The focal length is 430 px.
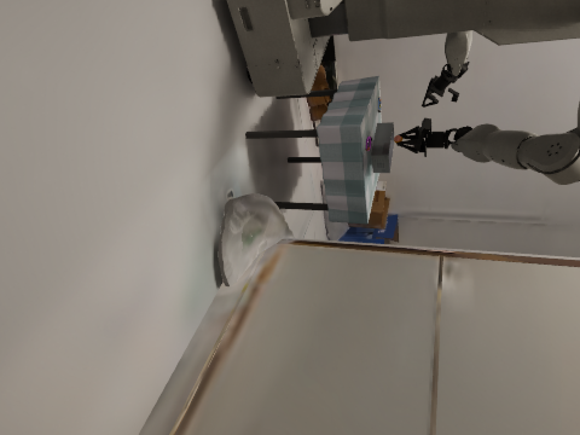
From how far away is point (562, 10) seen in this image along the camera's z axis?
1.307 meters

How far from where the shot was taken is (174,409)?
1151 millimetres

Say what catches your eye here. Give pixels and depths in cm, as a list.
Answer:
- grey open box (382, 160): 169.6 cm

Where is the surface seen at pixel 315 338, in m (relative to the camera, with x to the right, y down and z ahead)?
(0.074, 0.352, 1.271)

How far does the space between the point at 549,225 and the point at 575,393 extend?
2.061 m

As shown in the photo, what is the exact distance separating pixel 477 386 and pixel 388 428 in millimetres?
247

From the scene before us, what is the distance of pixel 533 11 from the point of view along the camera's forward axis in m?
1.325

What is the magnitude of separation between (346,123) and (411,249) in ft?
1.575

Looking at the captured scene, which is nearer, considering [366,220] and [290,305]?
[290,305]

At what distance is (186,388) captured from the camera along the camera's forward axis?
1.197 metres

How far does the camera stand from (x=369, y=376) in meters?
1.152

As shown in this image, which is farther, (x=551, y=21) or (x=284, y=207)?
(x=284, y=207)

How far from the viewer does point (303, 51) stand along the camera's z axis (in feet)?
4.882

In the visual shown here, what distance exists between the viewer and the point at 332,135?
1.509m

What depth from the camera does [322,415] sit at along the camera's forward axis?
1084mm

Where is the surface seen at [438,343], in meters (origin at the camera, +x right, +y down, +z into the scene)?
(0.395, 0.339, 1.200)

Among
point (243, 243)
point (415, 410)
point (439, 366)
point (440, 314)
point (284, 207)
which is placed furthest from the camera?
point (284, 207)

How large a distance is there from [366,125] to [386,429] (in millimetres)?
979
